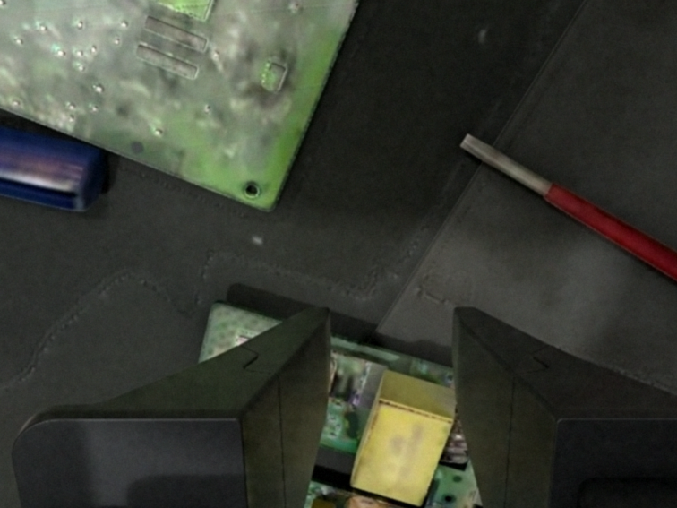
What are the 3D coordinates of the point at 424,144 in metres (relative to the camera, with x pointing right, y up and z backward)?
(0.020, 0.026, -0.244)

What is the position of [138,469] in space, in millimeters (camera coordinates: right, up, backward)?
(-25, -27, -132)

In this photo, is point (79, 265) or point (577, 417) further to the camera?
point (79, 265)

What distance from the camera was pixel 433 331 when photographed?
26.3 centimetres

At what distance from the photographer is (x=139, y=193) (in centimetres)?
26.0

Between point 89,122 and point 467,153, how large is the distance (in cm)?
8.9

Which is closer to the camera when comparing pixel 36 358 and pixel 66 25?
pixel 66 25

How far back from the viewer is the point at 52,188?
247 mm

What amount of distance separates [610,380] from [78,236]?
0.17 m

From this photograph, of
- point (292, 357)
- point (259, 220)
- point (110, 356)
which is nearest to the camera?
point (292, 357)

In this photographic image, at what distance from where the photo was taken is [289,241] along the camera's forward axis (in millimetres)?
261

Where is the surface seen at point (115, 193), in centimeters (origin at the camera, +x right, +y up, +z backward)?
(-5.5, 1.5, -26.1)

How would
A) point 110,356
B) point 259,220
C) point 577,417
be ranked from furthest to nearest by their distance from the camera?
point 110,356
point 259,220
point 577,417

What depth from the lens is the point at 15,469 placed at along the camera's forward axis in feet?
0.43

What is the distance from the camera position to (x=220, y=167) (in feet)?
0.82

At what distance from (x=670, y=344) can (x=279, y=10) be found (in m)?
0.12

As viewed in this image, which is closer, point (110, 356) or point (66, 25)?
point (66, 25)

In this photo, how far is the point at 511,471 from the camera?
0.497 feet

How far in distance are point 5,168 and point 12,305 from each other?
0.164 feet

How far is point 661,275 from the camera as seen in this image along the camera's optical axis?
9.71 inches

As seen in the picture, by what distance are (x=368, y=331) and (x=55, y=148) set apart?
0.292 ft

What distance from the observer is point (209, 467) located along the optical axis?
0.430ft

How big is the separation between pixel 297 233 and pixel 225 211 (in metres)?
0.02
